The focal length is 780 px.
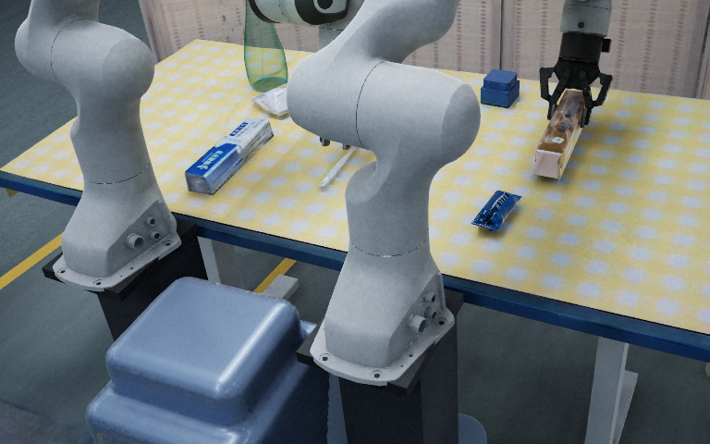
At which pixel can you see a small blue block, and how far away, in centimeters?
[504, 94], 163.3 centimeters

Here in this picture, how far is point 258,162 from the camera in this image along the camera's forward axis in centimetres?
155.7

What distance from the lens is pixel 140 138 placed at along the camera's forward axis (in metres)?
1.249

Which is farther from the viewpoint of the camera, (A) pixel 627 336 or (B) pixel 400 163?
(A) pixel 627 336

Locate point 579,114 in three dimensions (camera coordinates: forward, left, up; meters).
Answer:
(1.467, -0.422, 0.203)

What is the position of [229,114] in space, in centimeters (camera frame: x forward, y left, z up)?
(173.8, 27.9, 24.0)

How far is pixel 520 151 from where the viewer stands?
1506 mm

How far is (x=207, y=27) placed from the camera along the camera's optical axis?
2.155m

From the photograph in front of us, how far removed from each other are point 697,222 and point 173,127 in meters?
1.074

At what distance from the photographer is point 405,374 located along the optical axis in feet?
3.412

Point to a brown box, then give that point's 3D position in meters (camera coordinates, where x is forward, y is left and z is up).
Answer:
(564, 134), at (1.417, -0.380, 0.159)

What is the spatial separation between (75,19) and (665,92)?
152.5cm

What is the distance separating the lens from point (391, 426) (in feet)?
3.968

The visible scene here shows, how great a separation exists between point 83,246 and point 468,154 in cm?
72.7

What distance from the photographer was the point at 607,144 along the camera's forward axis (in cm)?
149.8

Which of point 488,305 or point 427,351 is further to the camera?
point 488,305

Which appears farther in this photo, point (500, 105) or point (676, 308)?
point (500, 105)

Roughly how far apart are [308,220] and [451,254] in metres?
0.270

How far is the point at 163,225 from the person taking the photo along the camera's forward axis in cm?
132.0
